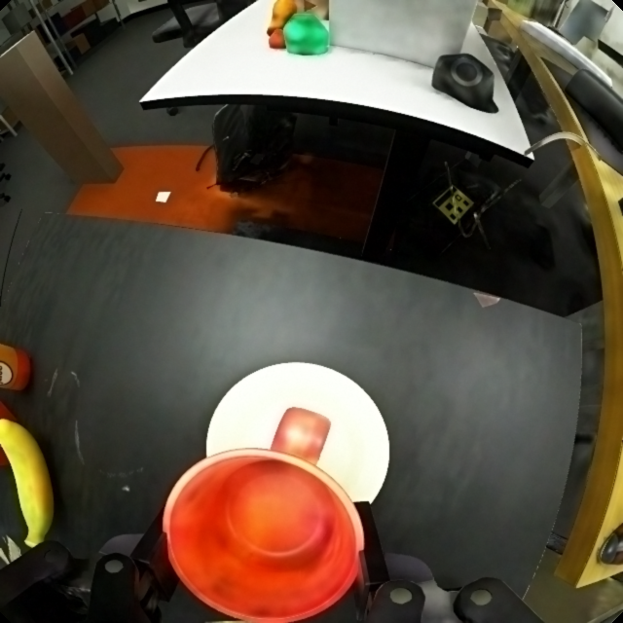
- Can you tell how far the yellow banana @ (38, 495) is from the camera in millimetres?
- From the viewpoint of this photo, the yellow banana @ (38, 495) is 113 mm away.
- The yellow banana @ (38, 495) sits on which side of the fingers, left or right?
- The yellow banana @ (38, 495) is positioned to the gripper's left.
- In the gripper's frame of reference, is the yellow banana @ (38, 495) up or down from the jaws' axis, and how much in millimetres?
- Viewed through the wrist-mounted camera, the yellow banana @ (38, 495) is displaced vertically from the gripper's boresight by 52 mm down.
